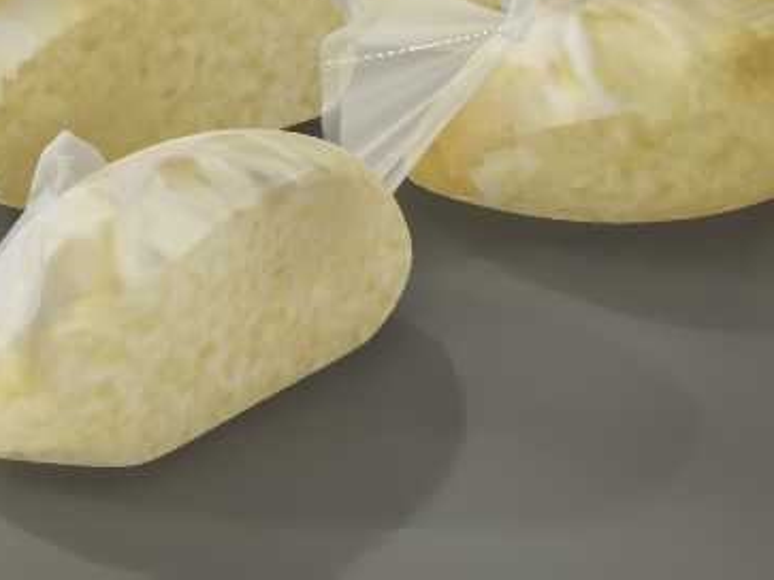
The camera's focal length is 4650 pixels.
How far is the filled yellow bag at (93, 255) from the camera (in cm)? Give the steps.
Actual size ≈ 8.1 cm
Opposite edges: (76, 136), (125, 466)
Size in pixels = sqrt((125 - 76)^2 + (466 - 136)^2) = 334 px
Distance = focal length * actual size / size in pixels = 4650 * 8.1 / 334 = 112.8 cm
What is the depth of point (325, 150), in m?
1.166
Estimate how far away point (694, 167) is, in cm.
122.1
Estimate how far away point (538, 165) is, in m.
1.222
